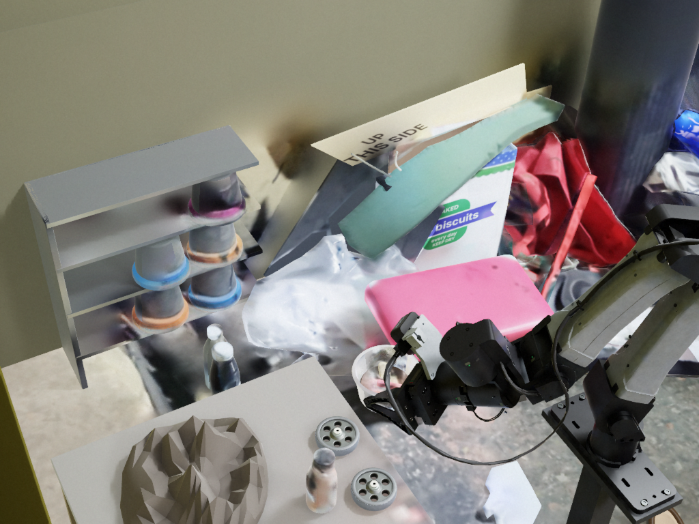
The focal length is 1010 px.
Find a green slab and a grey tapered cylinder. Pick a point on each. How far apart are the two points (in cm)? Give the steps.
Green slab: at (435, 172), depth ≈ 189.4 cm
Grey tapered cylinder: at (218, 210), depth ≈ 181.4 cm
Difference across the image ≈ 40.5 cm
Depth difference = 189.4 - 181.4 = 8.0 cm
Distance = √(difference across the image² + depth difference²) = √(40.5² + 8.0²) = 41.3 cm
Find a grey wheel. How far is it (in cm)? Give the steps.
Pixel: (371, 484)
Opposite edges: (350, 489), (397, 489)
Span in the image = 397 - 350 = 47 px
Real span ≈ 5.5 cm
Depth = focal length × real span / span in the image = 1010 × 5.5 / 47 = 118.2 cm
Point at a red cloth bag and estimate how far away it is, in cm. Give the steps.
Pixel: (584, 212)
Opposite edges: (511, 236), (597, 187)
Span in the image = √((597 - 511)² + (236 - 187)²) = 99 px
Real span ≈ 20.4 cm
Depth = focal length × real span / span in the image = 1010 × 20.4 / 99 = 208.1 cm
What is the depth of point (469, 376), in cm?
122.8
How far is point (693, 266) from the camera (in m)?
1.11
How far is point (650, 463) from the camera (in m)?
1.38
